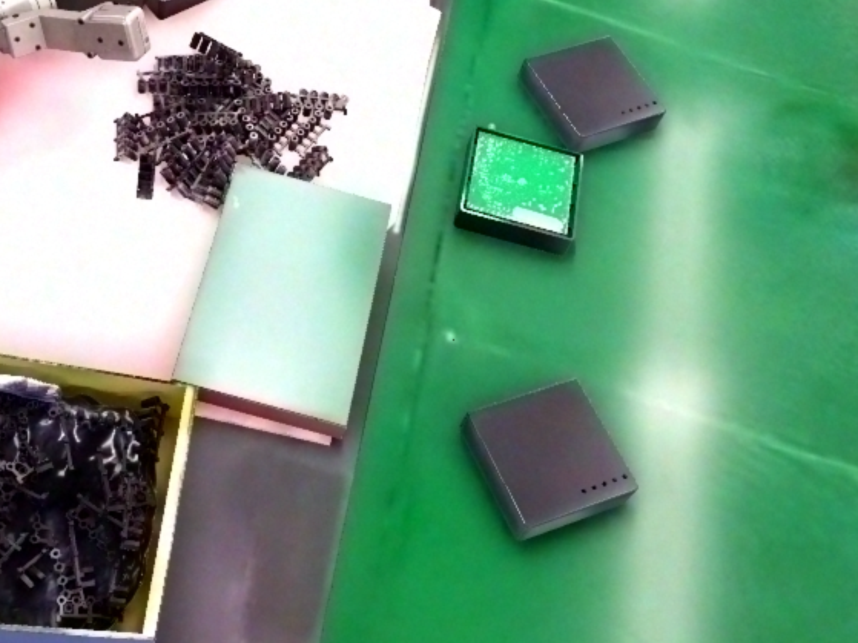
The green slab width?
=> ~143 millimetres
How much is the width of the dark grey housing near (561, 424)?
=> ~114 millimetres
Camera distance of the green slab?
=> ~1113 millimetres
Estimate the distance that separates the green slab near (309, 323) and the dark grey housing near (561, 424).
=> ~234 millimetres
